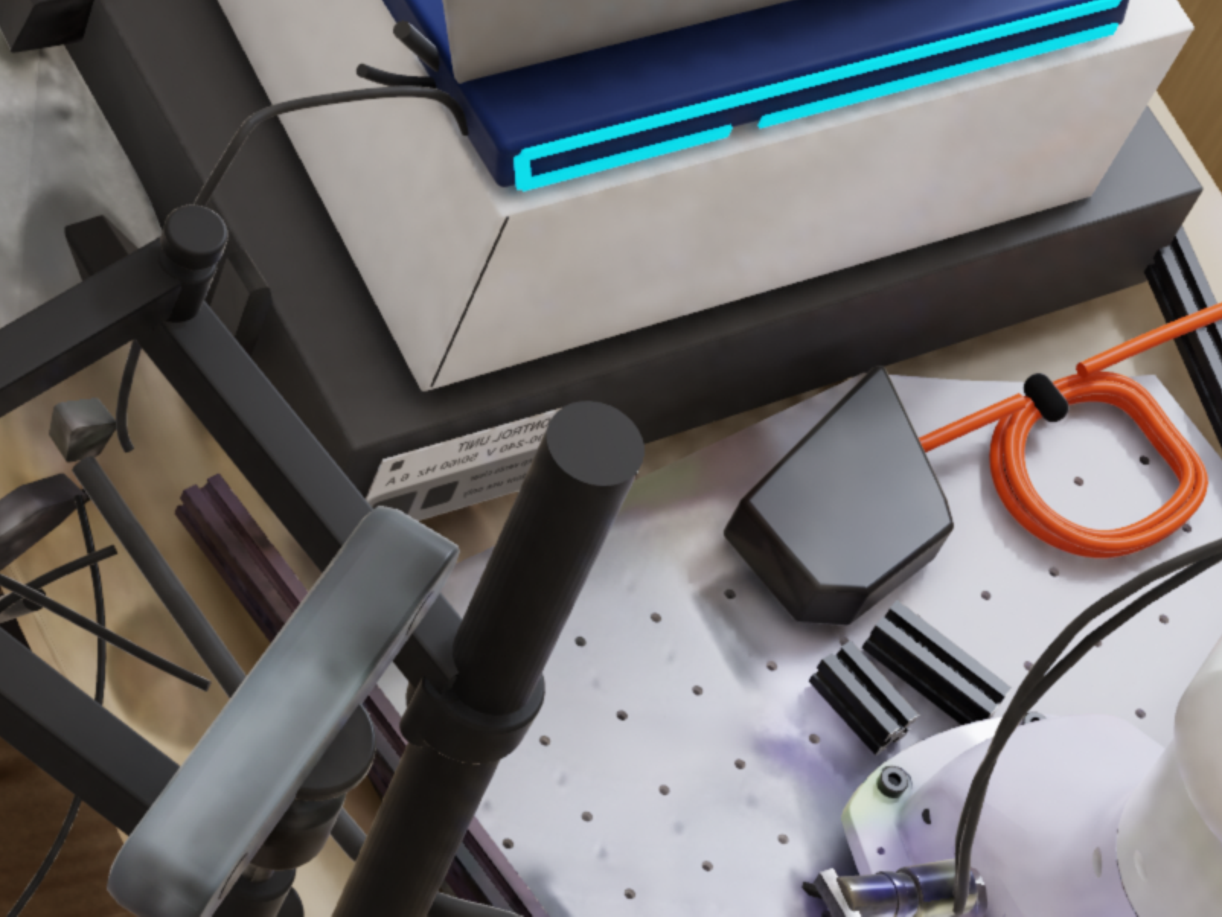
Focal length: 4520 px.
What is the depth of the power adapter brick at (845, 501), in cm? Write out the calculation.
Real span ≈ 8.0 cm
Edge pixels: (797, 444), (909, 577)
Apparent span = √((909 - 797)² + (577 - 444)²) = 174 px
Distance from the camera = focal length × real span / apparent span = 4520 × 8.0 / 174 = 207.8 cm
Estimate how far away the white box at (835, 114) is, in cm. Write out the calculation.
Real span ≈ 40.1 cm
Edge pixels: (350, 253), (1185, 14)
Apparent span = √((1185 - 350)² + (253 - 14)²) = 869 px
Distance from the camera = focal length × real span / apparent span = 4520 × 40.1 / 869 = 208.6 cm
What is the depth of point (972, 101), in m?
2.02
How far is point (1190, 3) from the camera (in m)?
3.02
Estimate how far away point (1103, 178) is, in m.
2.19
